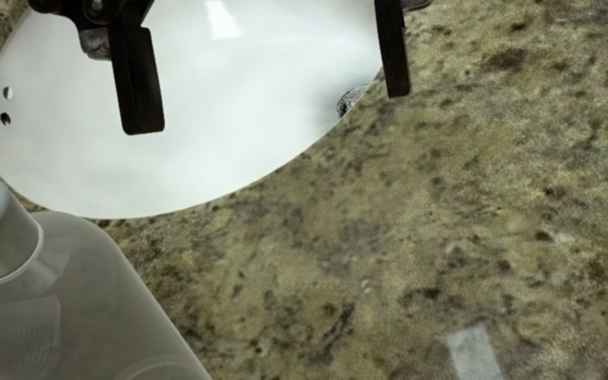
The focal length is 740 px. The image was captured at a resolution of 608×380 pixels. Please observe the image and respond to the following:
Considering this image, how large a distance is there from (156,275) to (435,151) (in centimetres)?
16.9

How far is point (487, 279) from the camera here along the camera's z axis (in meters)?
0.352

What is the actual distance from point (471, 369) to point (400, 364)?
0.031m

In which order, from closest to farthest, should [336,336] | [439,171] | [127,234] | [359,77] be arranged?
[336,336]
[439,171]
[127,234]
[359,77]

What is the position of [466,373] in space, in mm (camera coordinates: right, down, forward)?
(71, 80, 324)

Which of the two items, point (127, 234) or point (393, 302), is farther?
point (127, 234)

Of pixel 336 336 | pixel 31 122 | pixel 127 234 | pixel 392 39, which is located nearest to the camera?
pixel 392 39

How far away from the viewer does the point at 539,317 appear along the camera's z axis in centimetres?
33.2

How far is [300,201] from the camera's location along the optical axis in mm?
415

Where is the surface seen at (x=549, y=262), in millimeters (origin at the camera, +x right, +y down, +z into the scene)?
(116, 34, 349)

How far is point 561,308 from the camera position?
33.2 cm

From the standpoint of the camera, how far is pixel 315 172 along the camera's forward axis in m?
0.426

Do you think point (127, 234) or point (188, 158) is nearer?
point (127, 234)

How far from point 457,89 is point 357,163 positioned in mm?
78

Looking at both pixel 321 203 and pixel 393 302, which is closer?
pixel 393 302

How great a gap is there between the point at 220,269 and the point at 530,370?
16.7 centimetres

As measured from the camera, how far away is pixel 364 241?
0.385 meters

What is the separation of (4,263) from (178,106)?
1.632 ft

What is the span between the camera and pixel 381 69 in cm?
47.2

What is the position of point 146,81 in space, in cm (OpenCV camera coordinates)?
(-5.5, -3.8, 26.1)

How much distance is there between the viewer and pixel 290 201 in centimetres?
41.7

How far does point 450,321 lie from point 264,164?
1.125 ft

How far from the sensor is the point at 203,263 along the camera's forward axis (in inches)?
15.89
